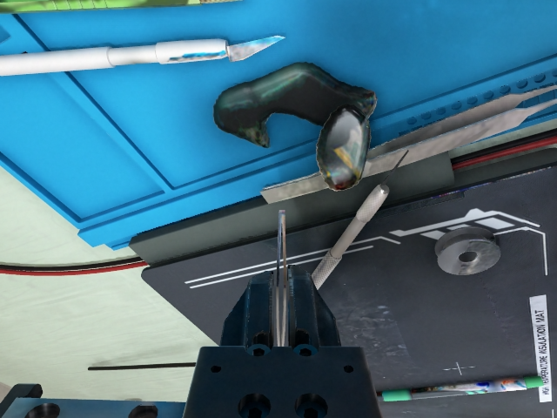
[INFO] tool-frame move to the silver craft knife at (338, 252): 3.1 cm right / 1.5 cm down / 4.4 cm forward
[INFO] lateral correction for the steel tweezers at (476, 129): 8.3 cm right
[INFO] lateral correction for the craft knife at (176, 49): 4.3 cm left
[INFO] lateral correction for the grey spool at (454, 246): 8.8 cm right
